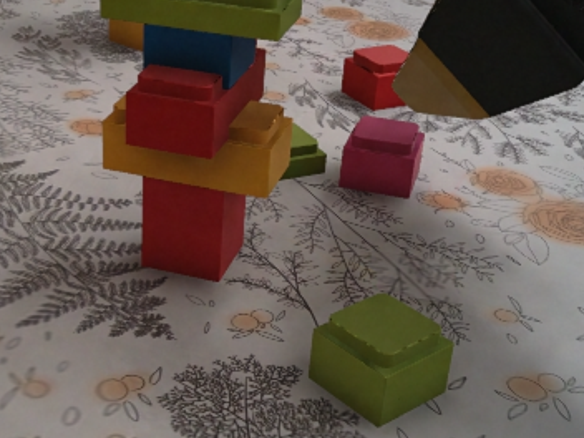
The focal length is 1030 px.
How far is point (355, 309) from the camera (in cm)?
32.8
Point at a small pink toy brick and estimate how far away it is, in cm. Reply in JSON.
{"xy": [385, 155], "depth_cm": 44.7}
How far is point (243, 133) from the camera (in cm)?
35.8
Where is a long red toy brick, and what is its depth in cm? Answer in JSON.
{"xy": [183, 108], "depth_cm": 34.1}
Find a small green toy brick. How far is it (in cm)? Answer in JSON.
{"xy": [374, 345], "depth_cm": 31.1}
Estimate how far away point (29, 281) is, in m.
0.384
